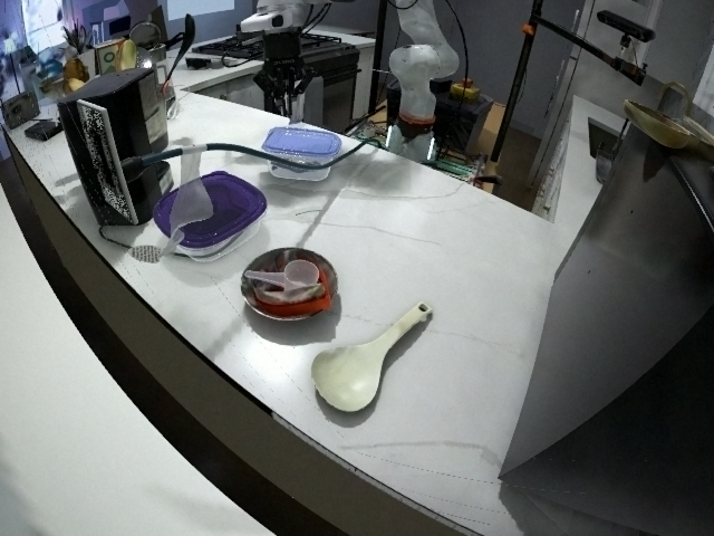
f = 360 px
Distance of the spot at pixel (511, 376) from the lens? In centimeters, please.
42.9 centimetres.
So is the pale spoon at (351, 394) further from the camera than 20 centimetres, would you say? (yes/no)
Yes.
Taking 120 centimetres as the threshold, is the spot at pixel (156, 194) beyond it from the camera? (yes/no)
No.
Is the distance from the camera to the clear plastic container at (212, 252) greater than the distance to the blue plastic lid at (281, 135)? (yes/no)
No.
